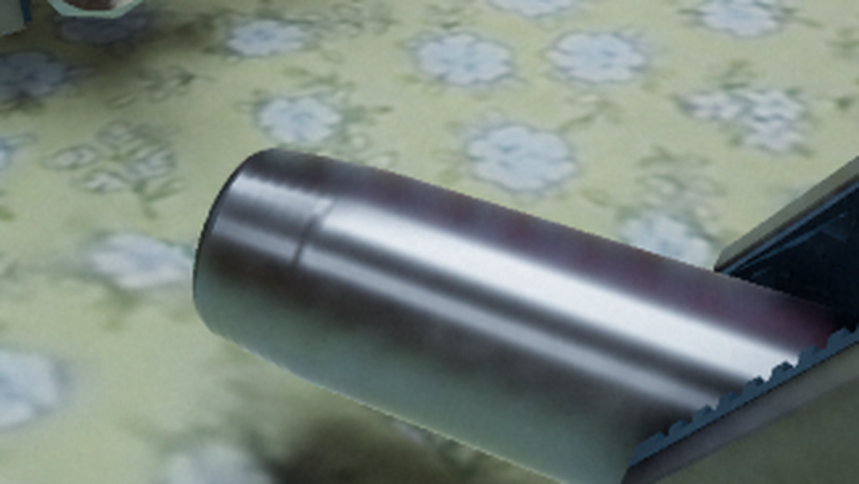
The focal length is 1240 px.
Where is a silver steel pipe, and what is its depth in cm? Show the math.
Position in the image: (305, 265)
Edge pixels: (477, 449), (548, 219)
Span in pixels = sqrt((548 - 477)^2 + (449 - 219)^2) = 241 px
True span: about 3.1 cm
Depth = focal length * true span / span in pixels = 1240 * 3.1 / 241 = 16.0 cm
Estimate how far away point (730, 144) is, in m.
0.282
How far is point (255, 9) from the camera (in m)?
0.333
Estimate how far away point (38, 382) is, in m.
0.220
